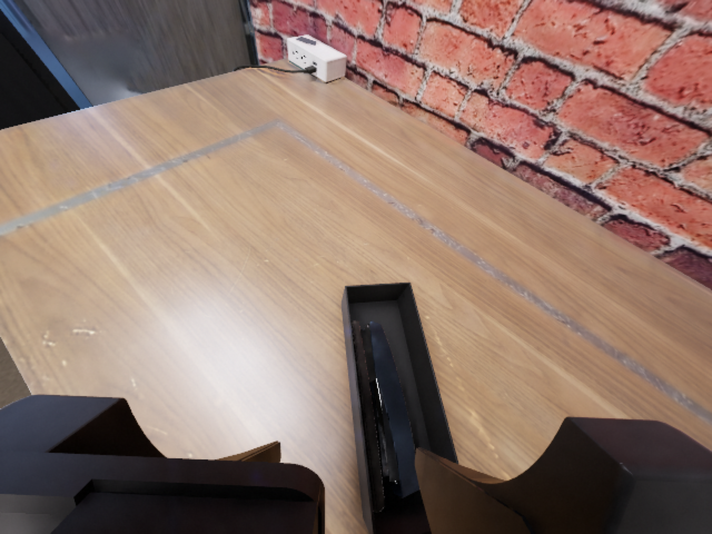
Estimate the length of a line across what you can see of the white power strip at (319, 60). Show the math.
True size: about 15.7 cm
Opposite edges: (287, 43), (344, 74)
Size in pixels = sqrt((344 - 287)^2 + (74 - 43)^2) = 65 px
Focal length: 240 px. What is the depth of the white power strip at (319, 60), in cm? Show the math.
Distance from the camera = focal length * true size / size in pixels = 240 * 15.7 / 65 = 58.0 cm
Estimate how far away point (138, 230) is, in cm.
31.7
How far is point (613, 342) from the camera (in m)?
0.33
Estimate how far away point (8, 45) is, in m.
0.93
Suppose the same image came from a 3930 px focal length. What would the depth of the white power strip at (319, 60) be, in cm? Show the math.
Distance from the camera = focal length * true size / size in pixels = 3930 * 15.7 / 65 = 949.2 cm
